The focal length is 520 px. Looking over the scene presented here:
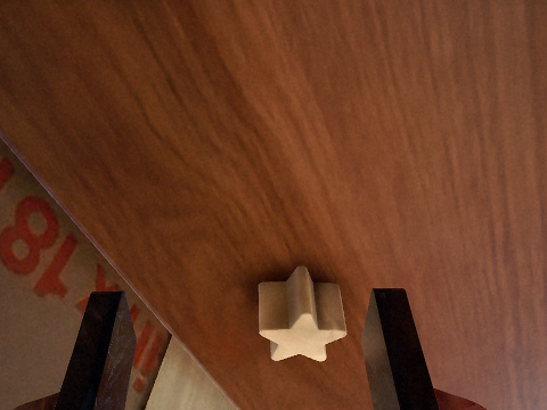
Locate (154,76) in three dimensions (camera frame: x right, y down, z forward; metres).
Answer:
(-0.036, -0.039, 0.158)

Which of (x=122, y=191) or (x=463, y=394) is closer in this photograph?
(x=122, y=191)

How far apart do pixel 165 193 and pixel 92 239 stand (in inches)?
1.60

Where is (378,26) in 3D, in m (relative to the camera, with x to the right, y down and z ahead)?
(0.030, -0.051, 0.150)

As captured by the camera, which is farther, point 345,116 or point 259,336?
point 259,336

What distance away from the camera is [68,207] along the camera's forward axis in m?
0.192

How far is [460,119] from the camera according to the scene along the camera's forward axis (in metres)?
0.172

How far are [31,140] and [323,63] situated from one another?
9.9 centimetres

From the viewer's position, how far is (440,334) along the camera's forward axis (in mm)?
255

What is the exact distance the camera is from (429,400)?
9.8 centimetres

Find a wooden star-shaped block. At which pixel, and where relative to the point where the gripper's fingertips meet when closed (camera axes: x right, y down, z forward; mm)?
[307,326], offset (19, 24, 75)

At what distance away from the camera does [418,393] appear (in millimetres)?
99

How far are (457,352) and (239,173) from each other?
15.9cm

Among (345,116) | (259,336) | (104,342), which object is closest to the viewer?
(104,342)

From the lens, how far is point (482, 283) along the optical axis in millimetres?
230

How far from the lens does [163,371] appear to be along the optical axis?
27.3 centimetres

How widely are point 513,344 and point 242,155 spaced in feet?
0.584

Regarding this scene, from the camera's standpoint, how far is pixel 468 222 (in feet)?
0.671
